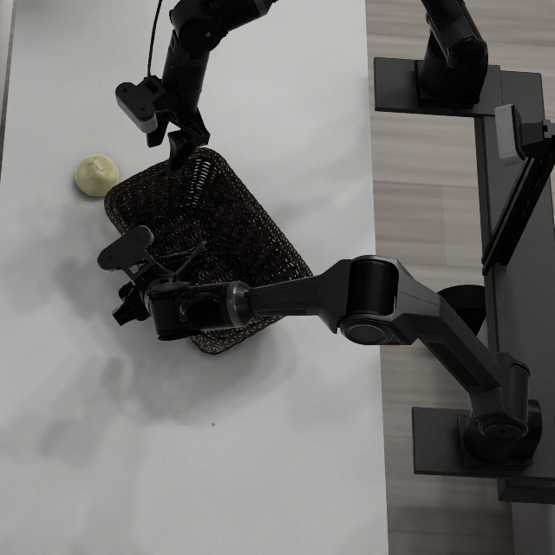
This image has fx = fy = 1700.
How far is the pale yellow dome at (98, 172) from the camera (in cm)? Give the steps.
True size ≈ 6.3 cm
Edge pixels: (80, 189), (111, 161)
Size in the image = √((111 − 80)² + (189 − 161)²) = 42 px
Distance from the camera = focal length × true size ÷ size in the image = 1700 × 6.3 ÷ 42 = 255.0 cm
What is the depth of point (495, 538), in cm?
311.8
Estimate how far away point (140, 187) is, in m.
2.44
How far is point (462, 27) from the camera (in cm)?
244.5
